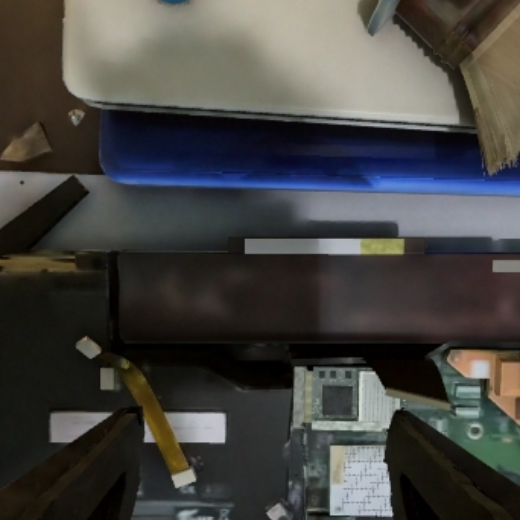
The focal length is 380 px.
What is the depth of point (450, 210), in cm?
20.6
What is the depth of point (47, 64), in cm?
20.5
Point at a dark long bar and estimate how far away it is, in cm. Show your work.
Location: (424, 286)
Endpoints: (327, 236), (327, 343)
Span in pixels = 343 - 236 = 107 px
True span ≈ 5.1 cm
Depth = focal length * true span / span in pixels = 380 * 5.1 / 107 = 18.1 cm
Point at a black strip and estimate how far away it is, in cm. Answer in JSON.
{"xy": [38, 222], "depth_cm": 20.1}
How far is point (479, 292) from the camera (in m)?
0.18
